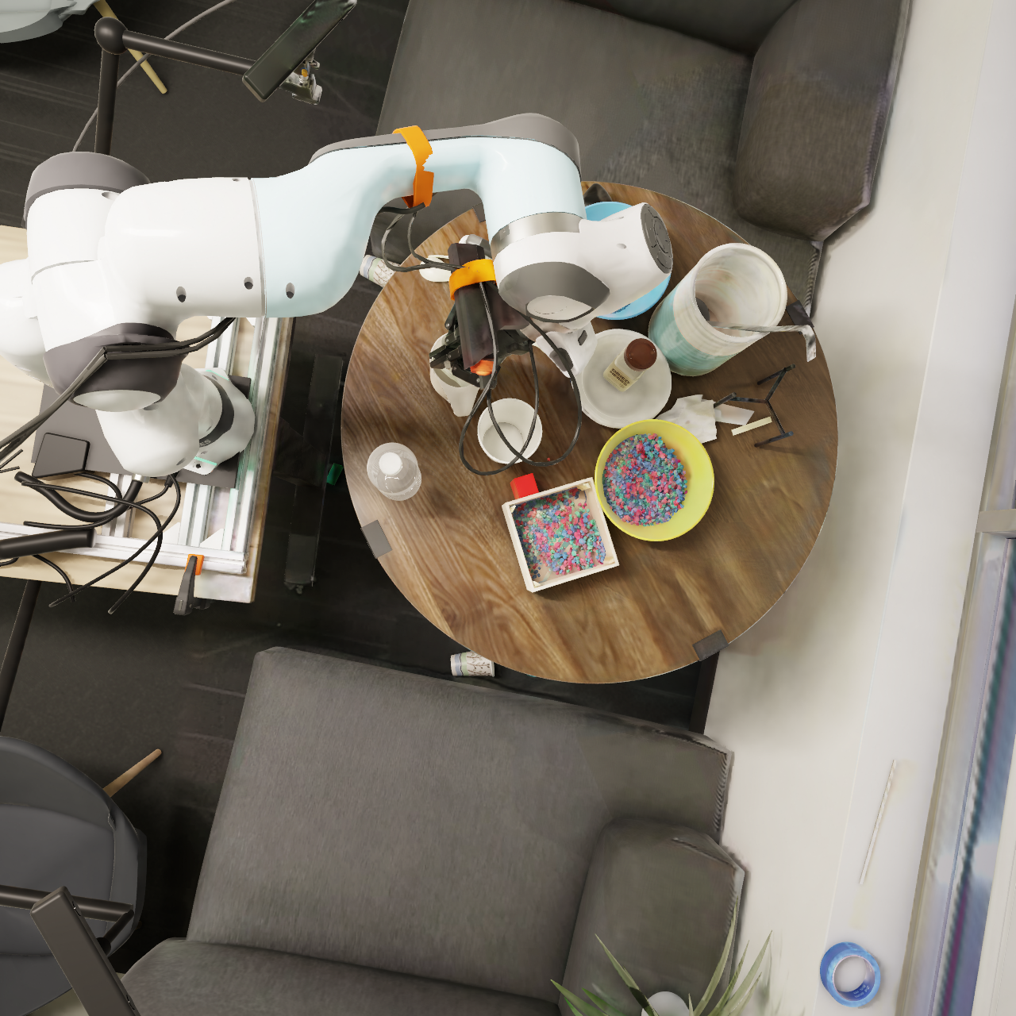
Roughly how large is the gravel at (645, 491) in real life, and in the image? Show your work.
True size ≈ 13.7 cm
Opposite edges: (636, 434), (651, 525)
Size in the image = √((651 − 636)² + (525 − 434)²) = 92 px
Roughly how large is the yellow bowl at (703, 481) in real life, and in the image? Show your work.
True size ≈ 17.6 cm
Opposite edges: (611, 437), (697, 523)
Size in the image = √((697 − 611)² + (523 − 437)²) = 122 px
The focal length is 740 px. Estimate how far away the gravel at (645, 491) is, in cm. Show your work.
Depth = focal length × true size ÷ size in the image = 740 × 13.7 ÷ 92 = 110.2 cm
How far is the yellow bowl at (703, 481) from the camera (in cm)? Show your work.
Depth = focal length × true size ÷ size in the image = 740 × 17.6 ÷ 122 = 106.8 cm
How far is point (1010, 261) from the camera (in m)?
1.422
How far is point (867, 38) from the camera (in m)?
1.714
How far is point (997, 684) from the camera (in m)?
1.345
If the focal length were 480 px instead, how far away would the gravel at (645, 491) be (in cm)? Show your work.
Depth = focal length × true size ÷ size in the image = 480 × 13.7 ÷ 92 = 71.5 cm
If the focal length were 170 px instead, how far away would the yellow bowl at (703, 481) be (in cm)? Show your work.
Depth = focal length × true size ÷ size in the image = 170 × 17.6 ÷ 122 = 24.5 cm
